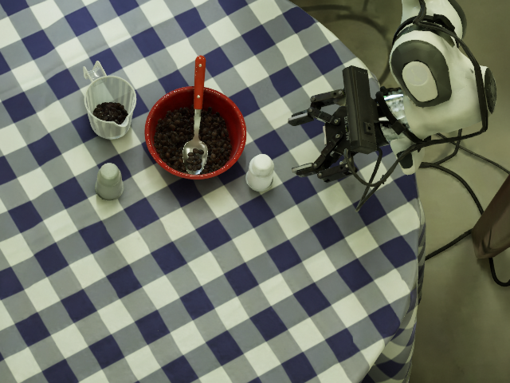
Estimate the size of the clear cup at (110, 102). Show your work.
Actual size ≈ 10.8 cm
Edge pixels: (109, 75), (112, 139)
Apparent size = √((112 − 109)² + (139 − 75)²) = 64 px
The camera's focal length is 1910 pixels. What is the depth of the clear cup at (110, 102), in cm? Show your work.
Depth = focal length × actual size ÷ apparent size = 1910 × 10.8 ÷ 64 = 322.3 cm
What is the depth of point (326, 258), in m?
3.062
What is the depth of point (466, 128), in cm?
399.1
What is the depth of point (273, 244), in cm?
306.4
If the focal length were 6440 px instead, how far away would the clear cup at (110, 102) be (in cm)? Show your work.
Depth = focal length × actual size ÷ apparent size = 6440 × 10.8 ÷ 64 = 1086.8 cm
